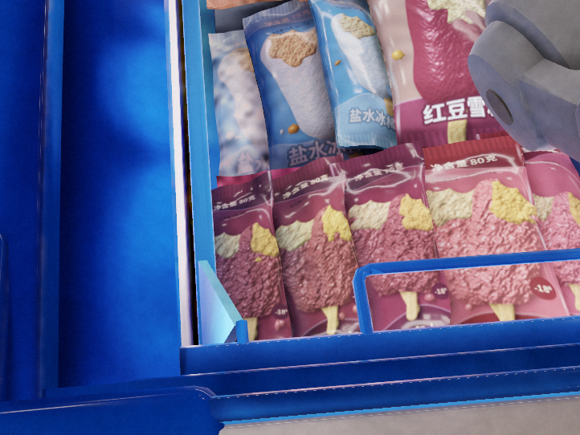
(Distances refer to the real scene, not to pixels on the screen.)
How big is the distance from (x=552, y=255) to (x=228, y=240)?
24.1cm

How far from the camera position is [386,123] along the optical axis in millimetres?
683

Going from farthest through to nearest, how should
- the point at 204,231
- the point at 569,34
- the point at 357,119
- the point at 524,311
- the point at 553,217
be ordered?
1. the point at 357,119
2. the point at 553,217
3. the point at 524,311
4. the point at 204,231
5. the point at 569,34

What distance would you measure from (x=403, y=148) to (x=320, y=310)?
14.9cm

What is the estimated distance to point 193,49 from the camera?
0.58 metres

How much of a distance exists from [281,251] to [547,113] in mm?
256

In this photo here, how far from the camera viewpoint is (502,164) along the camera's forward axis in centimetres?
60.3

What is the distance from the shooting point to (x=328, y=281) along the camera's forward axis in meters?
0.55

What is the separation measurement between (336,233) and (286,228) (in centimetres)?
3.3

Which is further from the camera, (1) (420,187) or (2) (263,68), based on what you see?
(2) (263,68)

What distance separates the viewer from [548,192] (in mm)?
595

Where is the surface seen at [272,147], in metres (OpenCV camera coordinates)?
(-0.014, -0.055, 0.675)

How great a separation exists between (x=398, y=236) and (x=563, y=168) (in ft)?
0.44

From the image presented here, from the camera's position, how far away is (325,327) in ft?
1.76

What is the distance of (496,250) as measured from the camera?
564mm

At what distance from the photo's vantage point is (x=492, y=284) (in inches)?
21.71

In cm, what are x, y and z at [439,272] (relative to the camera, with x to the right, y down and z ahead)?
(9.7, 3.6, 56.3)

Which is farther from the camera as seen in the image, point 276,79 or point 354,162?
point 276,79

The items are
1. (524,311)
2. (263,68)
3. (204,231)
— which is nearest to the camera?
(204,231)

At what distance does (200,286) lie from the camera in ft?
1.59

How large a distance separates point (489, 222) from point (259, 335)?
0.562 ft

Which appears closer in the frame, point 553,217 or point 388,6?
point 553,217

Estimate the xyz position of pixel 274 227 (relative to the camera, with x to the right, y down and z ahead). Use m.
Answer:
(-0.011, 0.007, 0.580)
